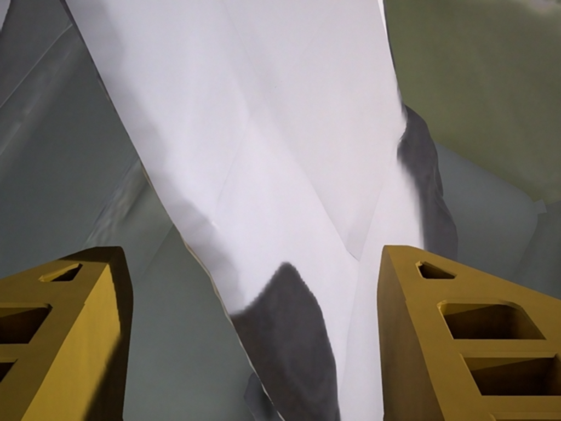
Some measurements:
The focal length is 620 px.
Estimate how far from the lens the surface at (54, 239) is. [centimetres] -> 15.0 centimetres.
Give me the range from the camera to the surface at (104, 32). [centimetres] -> The camera is 7.0 centimetres from the surface at (104, 32).
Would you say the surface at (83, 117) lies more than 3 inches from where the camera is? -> yep
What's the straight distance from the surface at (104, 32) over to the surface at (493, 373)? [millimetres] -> Approximately 60 millimetres.
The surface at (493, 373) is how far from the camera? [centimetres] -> Its depth is about 7.3 centimetres.
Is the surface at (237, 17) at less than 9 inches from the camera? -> yep
